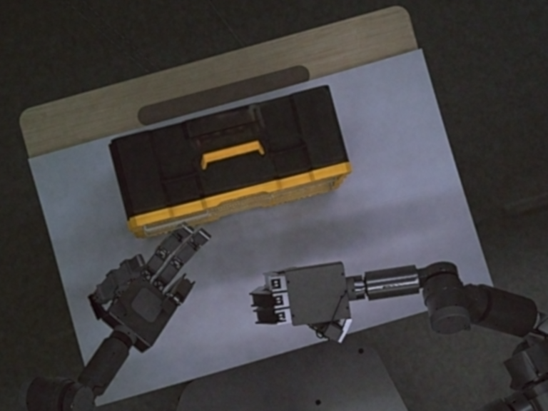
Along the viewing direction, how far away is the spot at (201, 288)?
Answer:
265 cm
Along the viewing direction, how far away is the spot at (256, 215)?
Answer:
267 cm
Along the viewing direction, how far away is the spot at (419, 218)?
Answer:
268 cm
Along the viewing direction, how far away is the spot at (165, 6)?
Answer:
347 cm
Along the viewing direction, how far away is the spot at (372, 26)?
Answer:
273 cm
